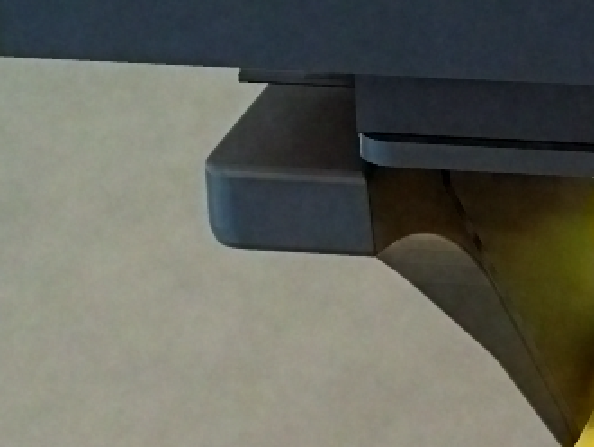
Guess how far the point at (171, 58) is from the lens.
0.417 meters
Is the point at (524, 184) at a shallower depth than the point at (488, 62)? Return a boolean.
false
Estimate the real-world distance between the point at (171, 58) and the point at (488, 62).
0.033 meters
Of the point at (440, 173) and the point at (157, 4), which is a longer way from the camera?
the point at (440, 173)
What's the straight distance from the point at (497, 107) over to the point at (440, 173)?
0.038 meters
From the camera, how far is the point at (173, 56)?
0.417 meters
